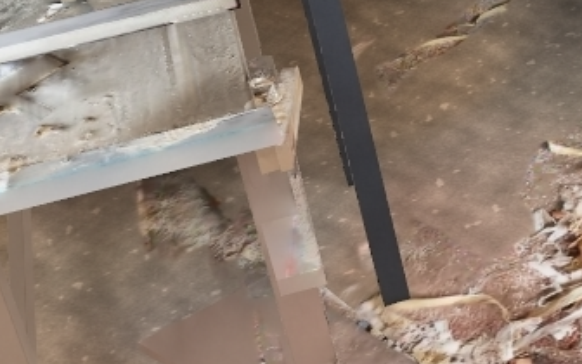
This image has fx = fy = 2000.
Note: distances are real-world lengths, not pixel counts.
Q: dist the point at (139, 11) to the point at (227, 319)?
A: Roughly 2.8 ft in a straight line.
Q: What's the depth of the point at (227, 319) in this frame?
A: Estimated at 12.7 ft.
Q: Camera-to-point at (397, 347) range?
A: Depth: 12.1 ft.
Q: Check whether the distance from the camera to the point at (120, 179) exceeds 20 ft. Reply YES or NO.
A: NO
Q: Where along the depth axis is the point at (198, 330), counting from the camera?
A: That's 12.7 ft.
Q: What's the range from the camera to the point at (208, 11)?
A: Close to 10.5 ft.
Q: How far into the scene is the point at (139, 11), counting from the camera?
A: 10.5 ft or so.
